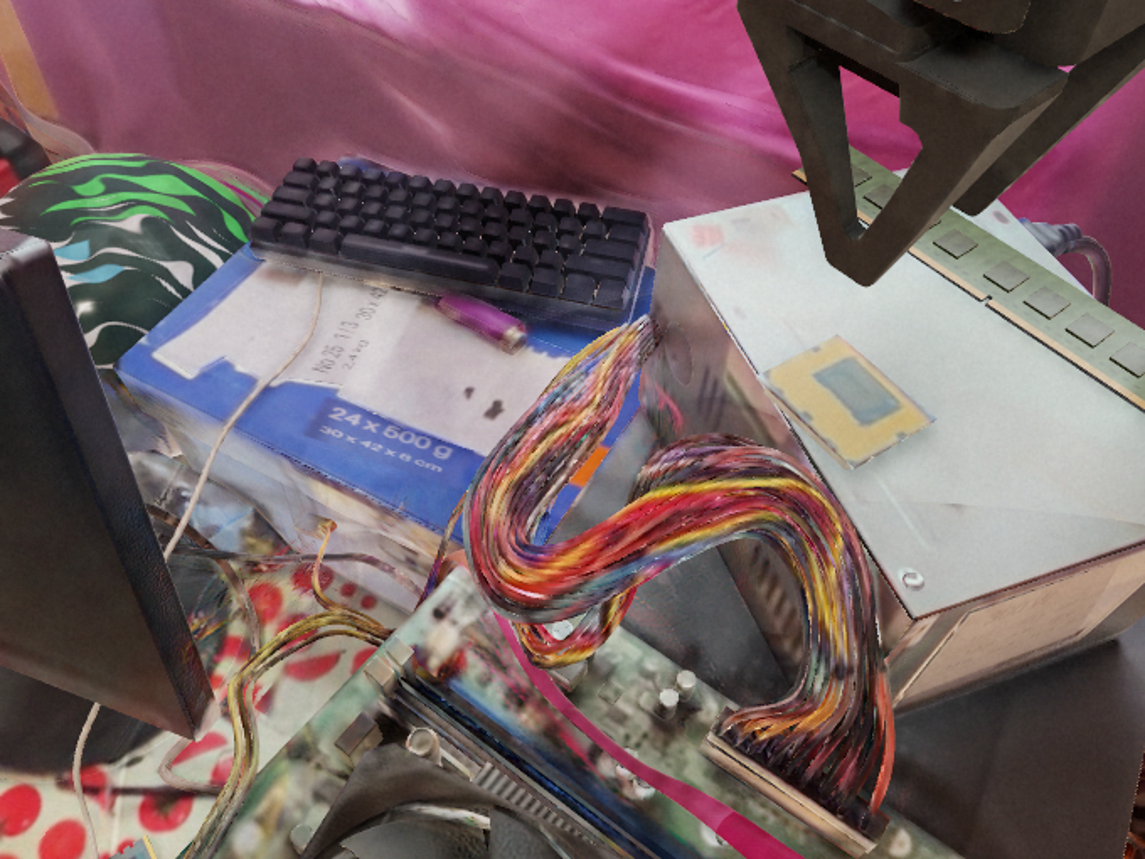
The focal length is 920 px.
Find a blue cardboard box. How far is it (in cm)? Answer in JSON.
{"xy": [312, 421], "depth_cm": 61.6}
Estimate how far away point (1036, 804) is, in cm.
26.9
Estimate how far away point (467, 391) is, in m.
0.629
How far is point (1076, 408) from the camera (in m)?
0.250
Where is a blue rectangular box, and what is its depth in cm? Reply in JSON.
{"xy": [406, 369], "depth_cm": 64.1}
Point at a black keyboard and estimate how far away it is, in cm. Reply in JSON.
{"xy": [346, 213], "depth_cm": 69.4}
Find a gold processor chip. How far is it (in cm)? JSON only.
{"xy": [830, 415], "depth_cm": 24.3}
